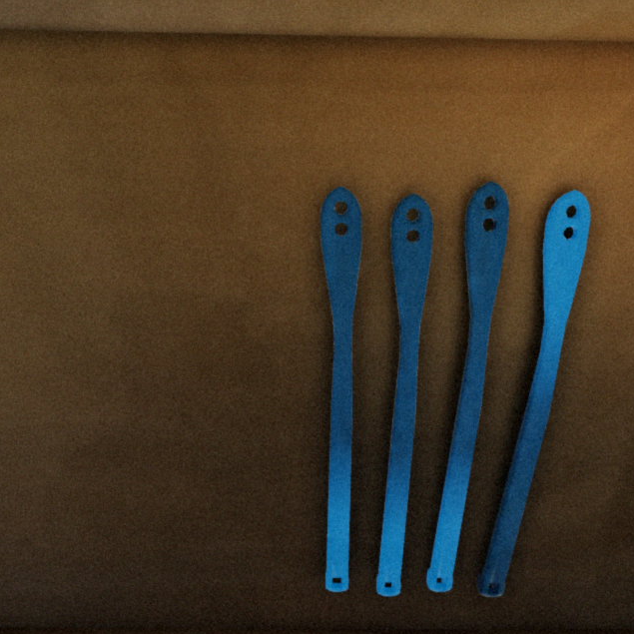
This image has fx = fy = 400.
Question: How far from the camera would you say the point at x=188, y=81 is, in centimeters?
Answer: 9.9

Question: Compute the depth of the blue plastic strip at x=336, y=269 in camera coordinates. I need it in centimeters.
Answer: 10.8

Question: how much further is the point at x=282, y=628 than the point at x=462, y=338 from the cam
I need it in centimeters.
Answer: 3.9

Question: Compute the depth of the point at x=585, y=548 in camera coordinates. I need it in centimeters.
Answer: 14.3

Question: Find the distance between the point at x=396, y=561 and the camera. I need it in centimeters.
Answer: 13.9

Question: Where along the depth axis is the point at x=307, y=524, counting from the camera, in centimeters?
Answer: 14.2

